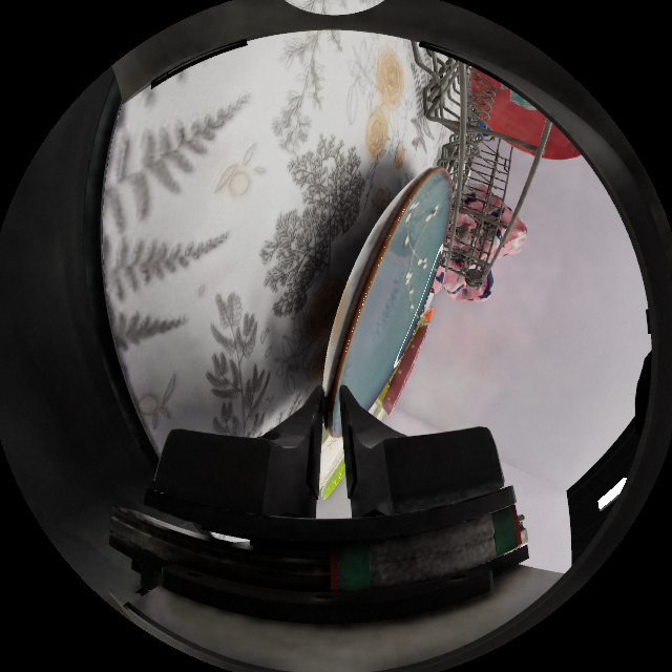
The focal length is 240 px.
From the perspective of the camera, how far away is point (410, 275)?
0.748ft

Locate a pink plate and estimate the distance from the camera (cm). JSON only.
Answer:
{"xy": [411, 354], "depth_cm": 36.5}

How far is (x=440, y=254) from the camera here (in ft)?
0.771

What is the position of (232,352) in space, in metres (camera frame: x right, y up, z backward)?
(-0.040, -0.006, -0.087)

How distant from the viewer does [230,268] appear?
7.0cm

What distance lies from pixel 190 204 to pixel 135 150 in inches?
0.84

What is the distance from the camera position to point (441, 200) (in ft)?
0.531

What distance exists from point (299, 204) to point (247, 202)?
0.082ft

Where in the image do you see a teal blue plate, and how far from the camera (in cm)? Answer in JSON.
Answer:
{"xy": [416, 217], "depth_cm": 16.1}

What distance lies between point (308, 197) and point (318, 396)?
0.305 ft

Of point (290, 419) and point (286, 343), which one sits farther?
point (286, 343)

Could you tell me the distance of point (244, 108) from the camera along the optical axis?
0.042m

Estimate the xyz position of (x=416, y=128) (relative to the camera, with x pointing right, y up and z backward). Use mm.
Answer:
(60, 156, -128)

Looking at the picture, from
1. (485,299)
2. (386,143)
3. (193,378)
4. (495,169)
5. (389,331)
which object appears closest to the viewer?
(193,378)

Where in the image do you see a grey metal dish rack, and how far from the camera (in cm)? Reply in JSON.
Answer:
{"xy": [477, 277], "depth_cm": 33.8}

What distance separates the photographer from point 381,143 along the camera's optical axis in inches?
4.09

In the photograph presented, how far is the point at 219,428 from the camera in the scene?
9.7 centimetres

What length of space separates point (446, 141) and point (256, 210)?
284 mm

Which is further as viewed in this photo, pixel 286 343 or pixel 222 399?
pixel 286 343

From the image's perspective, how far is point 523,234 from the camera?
13.44 inches
